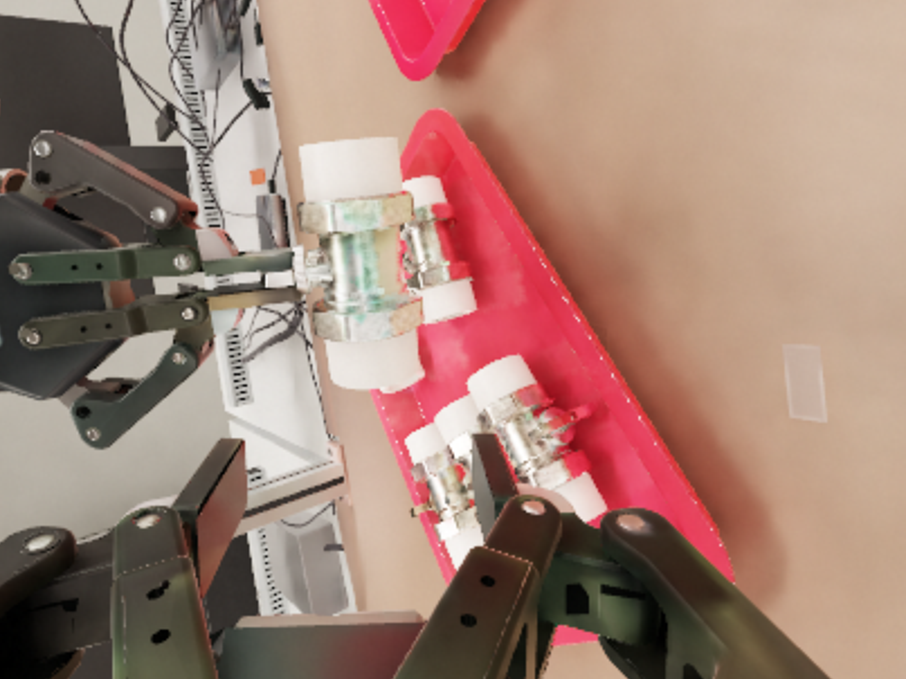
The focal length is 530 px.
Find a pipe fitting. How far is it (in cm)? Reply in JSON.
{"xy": [349, 252], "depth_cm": 21.4}
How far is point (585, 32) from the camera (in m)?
0.29
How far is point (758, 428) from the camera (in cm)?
24.1
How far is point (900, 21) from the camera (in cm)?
18.4
